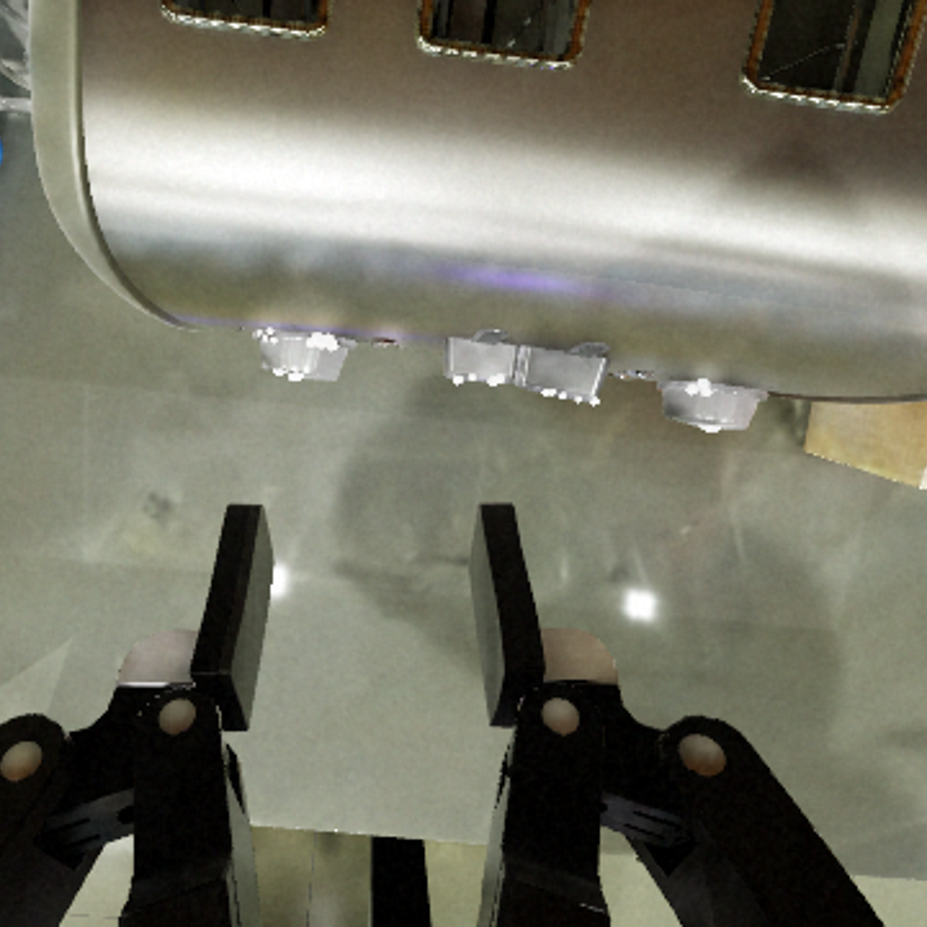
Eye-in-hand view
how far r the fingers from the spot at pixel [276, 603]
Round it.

About 28 centimeters.

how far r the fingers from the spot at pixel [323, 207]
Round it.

About 8 centimeters.

